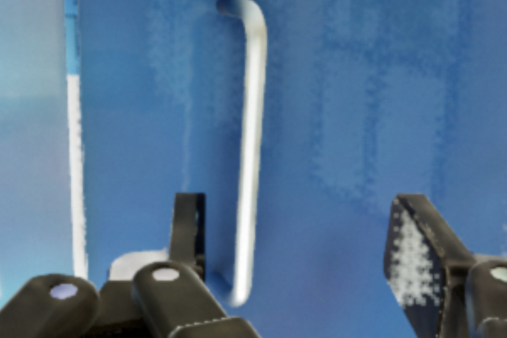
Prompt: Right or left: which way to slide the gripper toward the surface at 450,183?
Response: right

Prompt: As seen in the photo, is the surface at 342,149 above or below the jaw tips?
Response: above

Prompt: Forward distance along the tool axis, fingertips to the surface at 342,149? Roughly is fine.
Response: about 4 in

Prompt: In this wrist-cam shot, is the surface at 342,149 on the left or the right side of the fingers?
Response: right

